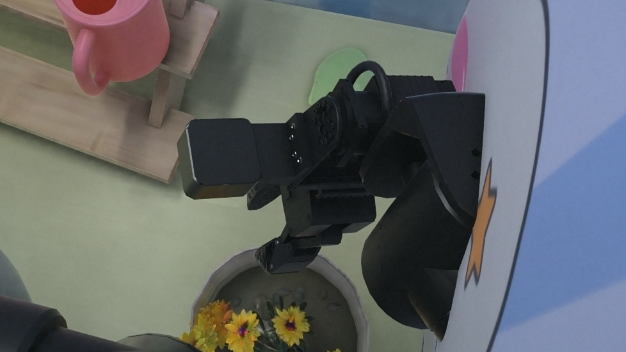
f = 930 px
depth of the point at (251, 55) (inches):
43.7
depth to the point at (193, 197) (inches):
24.1
the point at (284, 27) camera range (inches):
44.2
point-to-point distance the point at (284, 27)–the point at (251, 55) (inches):
2.1
